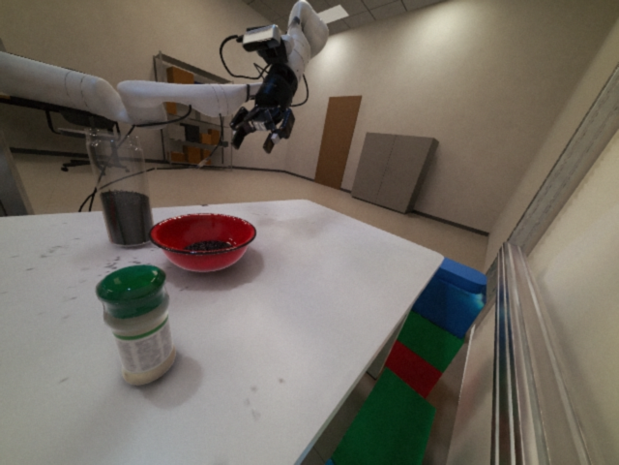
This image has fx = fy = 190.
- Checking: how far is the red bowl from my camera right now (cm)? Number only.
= 38.3
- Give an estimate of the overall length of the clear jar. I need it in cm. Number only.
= 18.0
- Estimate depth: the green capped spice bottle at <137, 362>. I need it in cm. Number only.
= 15.5
